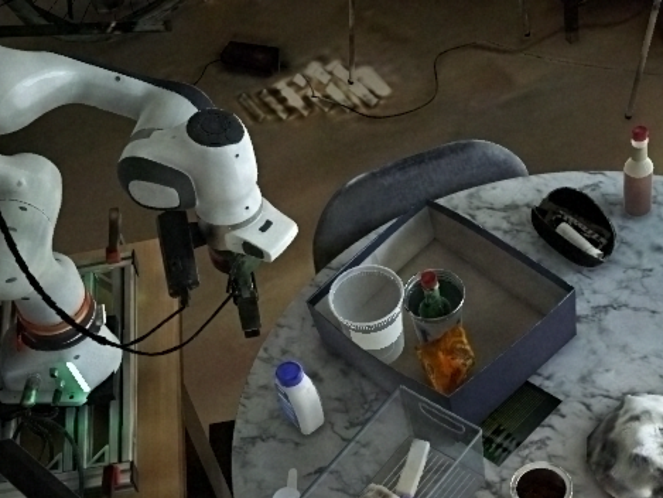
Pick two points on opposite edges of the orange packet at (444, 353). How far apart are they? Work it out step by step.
Physical size: about 7.8 cm
Edges: (436, 337), (461, 383)
Size in the image = sqrt((461 - 436)^2 + (383 - 337)^2) = 52 px
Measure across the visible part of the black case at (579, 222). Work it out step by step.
Physical size: about 10.3 cm
Edges: (554, 248), (597, 205)
Size in the image = sqrt((597 - 554)^2 + (248 - 205)^2) = 61 px
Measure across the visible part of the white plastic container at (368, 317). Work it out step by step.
Physical size: about 11.0 cm
Edges: (335, 314), (402, 314)
Size in the image = 402 - 335 = 67 px
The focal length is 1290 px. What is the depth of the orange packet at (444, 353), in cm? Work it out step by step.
Depth = focal length * physical size / size in the image = 1290 * 7.8 / 52 = 193.5 cm
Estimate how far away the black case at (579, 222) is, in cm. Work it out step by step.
Depth = focal length * physical size / size in the image = 1290 * 10.3 / 61 = 217.8 cm
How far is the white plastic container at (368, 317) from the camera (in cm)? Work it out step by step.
Depth = focal length * physical size / size in the image = 1290 * 11.0 / 67 = 211.8 cm
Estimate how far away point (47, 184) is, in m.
1.946
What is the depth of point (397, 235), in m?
2.109
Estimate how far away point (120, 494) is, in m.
2.067
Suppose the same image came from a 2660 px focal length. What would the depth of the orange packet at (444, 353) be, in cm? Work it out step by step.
Depth = focal length * physical size / size in the image = 2660 * 7.8 / 52 = 399.0 cm
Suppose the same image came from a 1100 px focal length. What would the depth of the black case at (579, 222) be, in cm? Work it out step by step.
Depth = focal length * physical size / size in the image = 1100 * 10.3 / 61 = 185.7 cm
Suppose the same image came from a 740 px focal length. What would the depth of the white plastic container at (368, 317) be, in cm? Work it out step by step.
Depth = focal length * physical size / size in the image = 740 * 11.0 / 67 = 121.5 cm
